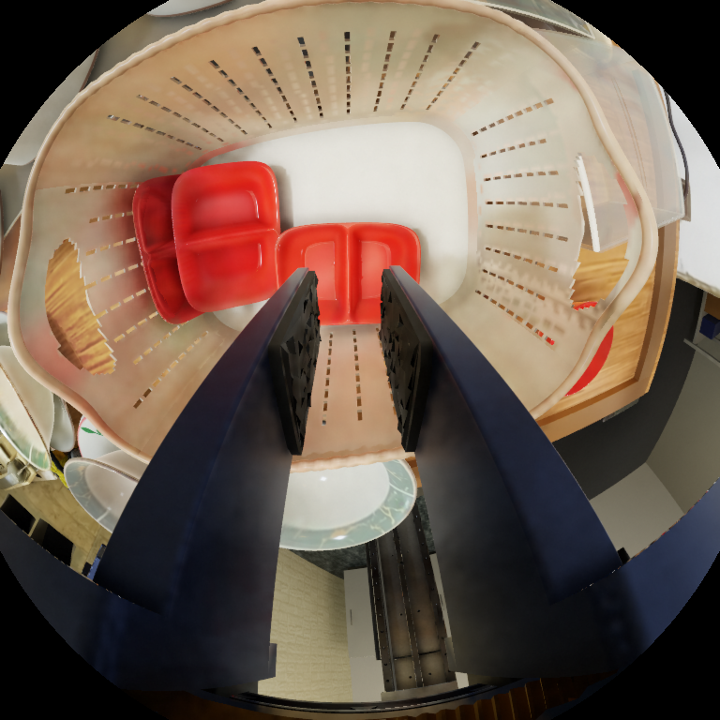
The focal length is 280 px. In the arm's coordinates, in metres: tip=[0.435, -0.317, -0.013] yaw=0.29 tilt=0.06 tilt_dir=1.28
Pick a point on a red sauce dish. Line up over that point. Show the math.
Red sauce dish: pixel (228, 242)
Spot straight below the gripper: (344, 266)
Offset right in the image ≈ -0.070 m
Offset up in the image ≈ 0.021 m
Image right, in the arm's axes = (cos(yaw), sin(yaw)) = (cos(0.29), sin(0.29)) = (0.958, 0.286)
Image up, in the arm's axes = (-sin(yaw), cos(yaw)) = (-0.286, 0.958)
Move = offset right · image right + offset up · image up = -0.070 · (0.958, 0.286) + 0.021 · (-0.286, 0.958) = (-0.073, 0.000) m
Target = tip + move = (0.435, -0.317) + (-0.073, 0.000) = (0.362, -0.317) m
Distance to move = √((-0.073)² + 0.000²) = 0.073 m
Lined up before moving (within 0.02 m)? 0.073 ≥ 0.02, so no
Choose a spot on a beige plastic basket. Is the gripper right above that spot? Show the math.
Beige plastic basket: pixel (418, 173)
Spot straight below the gripper: (344, 266)
Offset right in the image ≈ 0.046 m
Offset up in the image ≈ 0.060 m
Image right, in the arm's axes = (cos(yaw), sin(yaw)) = (cos(0.29), sin(0.29)) = (0.958, 0.286)
Image up, in the arm's axes = (-sin(yaw), cos(yaw)) = (-0.286, 0.958)
Move = offset right · image right + offset up · image up = 0.046 · (0.958, 0.286) + 0.060 · (-0.286, 0.958) = (0.027, 0.071) m
Target = tip + move = (0.435, -0.317) + (0.027, 0.071) = (0.462, -0.246) m
Distance to move = √(0.027² + 0.071²) = 0.076 m
Lined up (within 0.02 m)? 0.076 ≥ 0.02, so no
